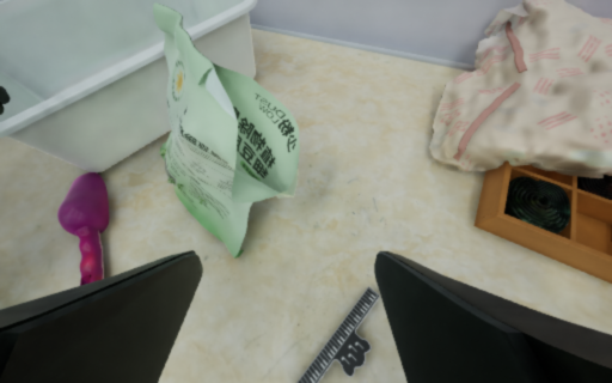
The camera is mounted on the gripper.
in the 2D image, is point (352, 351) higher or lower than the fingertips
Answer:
lower
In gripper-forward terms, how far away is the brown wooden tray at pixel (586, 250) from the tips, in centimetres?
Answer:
around 10.7 cm
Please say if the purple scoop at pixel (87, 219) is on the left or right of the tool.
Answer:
left
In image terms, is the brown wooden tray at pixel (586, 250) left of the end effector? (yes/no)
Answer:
no
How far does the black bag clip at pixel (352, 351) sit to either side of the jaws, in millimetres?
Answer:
right by 62 mm
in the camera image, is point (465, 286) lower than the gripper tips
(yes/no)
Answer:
yes
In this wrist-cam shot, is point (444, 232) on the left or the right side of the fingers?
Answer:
right
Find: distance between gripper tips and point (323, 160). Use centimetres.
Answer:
around 31.6 cm
